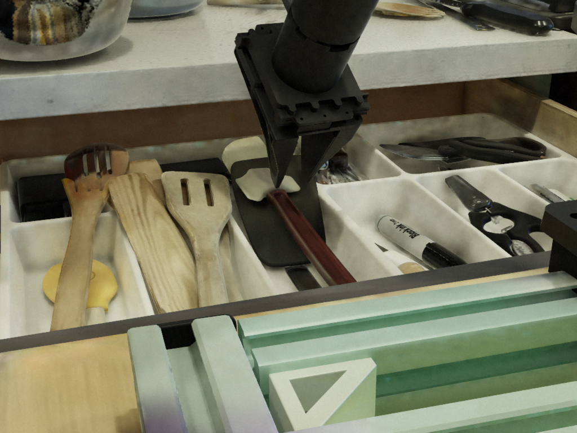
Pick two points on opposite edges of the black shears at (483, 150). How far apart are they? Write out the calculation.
Actual size ~ 16.3 cm
Edges: (393, 153), (547, 149)
Size in pixels = sqrt((547 - 393)**2 + (153 - 149)**2) = 154 px
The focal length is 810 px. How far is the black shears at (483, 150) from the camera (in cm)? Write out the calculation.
Depth = focal length * actual size / size in pixels = 810 * 16.3 / 154 = 85.7 cm
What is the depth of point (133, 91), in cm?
73.3
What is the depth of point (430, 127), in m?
0.961
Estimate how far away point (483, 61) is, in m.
0.834
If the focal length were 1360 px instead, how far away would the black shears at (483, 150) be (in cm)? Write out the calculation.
Depth = focal length * actual size / size in pixels = 1360 * 16.3 / 154 = 143.9 cm
